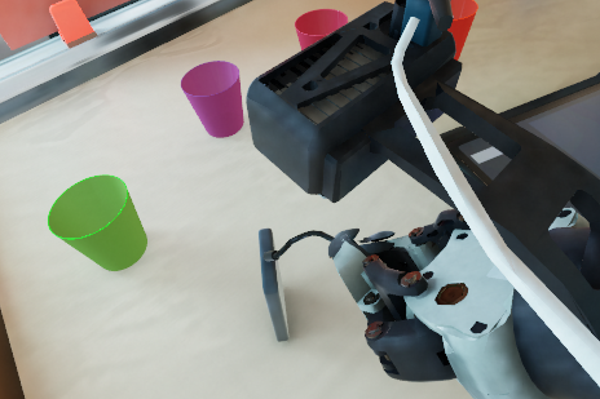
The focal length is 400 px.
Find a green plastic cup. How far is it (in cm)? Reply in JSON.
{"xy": [100, 234], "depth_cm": 37.7}
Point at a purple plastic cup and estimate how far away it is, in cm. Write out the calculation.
Location: (225, 109)
Edges: (208, 62), (215, 137)
Apparent size = √((215 − 208)² + (137 − 62)²) = 75 px
True size ≈ 10.6 cm
Depth = focal length × true size / apparent size = 400 × 10.6 / 75 = 56.5 cm
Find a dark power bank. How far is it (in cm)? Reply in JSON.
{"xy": [267, 278], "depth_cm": 29.0}
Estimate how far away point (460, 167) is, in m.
0.46
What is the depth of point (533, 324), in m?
0.12
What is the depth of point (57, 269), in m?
0.45
